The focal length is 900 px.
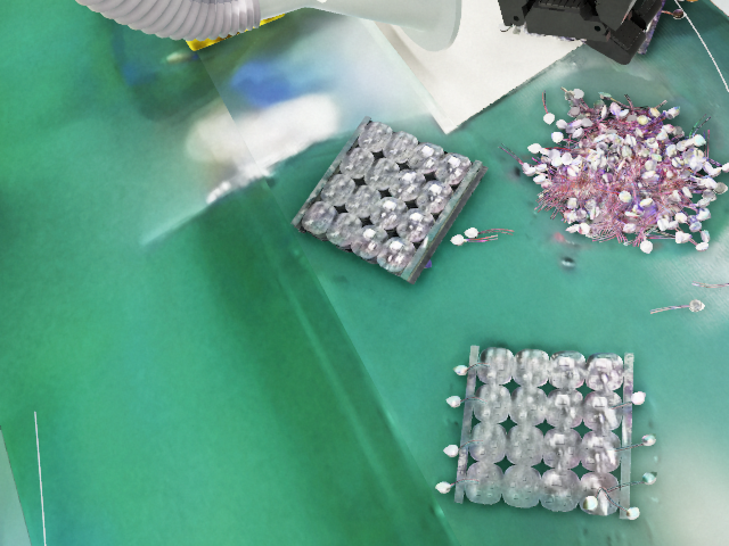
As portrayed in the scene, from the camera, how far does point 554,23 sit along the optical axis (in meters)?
0.53

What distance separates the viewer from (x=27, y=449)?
68.1 centimetres

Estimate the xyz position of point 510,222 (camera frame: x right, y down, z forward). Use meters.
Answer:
(0.105, -0.036, 0.649)

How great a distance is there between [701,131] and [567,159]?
0.309ft

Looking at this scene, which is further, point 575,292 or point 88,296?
point 88,296

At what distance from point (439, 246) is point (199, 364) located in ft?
0.65

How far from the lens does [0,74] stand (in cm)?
88.1

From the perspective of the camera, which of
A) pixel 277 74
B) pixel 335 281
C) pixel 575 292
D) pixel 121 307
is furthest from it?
pixel 277 74

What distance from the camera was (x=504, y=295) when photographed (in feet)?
2.05

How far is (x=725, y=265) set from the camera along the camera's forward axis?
1.938 ft

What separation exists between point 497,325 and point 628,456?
123 mm

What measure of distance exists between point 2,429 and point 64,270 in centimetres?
13.7

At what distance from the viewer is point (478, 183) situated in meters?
0.67

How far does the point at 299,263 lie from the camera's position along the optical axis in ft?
2.25

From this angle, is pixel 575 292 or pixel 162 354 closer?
pixel 575 292

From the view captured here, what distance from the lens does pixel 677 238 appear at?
60.4 cm

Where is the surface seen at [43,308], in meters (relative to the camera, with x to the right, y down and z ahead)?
(-0.262, 0.029, 0.737)
